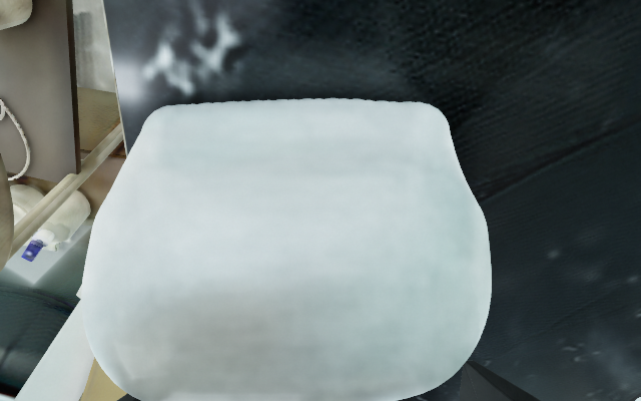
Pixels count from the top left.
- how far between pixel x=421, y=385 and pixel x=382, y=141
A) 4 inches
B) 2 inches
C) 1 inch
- B)
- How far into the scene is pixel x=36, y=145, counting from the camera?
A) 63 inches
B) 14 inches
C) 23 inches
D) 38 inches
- C)
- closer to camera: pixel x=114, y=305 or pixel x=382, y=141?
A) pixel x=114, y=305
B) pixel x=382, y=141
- A)
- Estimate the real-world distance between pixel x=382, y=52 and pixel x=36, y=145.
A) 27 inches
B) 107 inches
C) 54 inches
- A)
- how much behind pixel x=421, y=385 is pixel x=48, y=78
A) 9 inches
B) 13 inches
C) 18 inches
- C)
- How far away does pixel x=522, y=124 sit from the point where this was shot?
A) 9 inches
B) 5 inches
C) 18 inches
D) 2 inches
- B)
